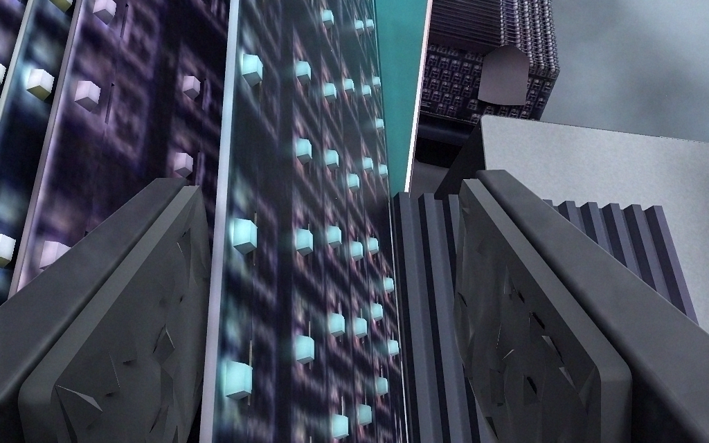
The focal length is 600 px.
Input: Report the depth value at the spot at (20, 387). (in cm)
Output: 3.6
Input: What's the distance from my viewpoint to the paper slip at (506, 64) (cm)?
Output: 96.2
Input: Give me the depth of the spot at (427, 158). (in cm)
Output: 117.0
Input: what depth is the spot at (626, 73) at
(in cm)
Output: 142.1
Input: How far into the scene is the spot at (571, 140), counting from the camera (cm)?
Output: 86.8
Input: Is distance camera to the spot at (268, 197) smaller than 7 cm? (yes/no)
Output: No
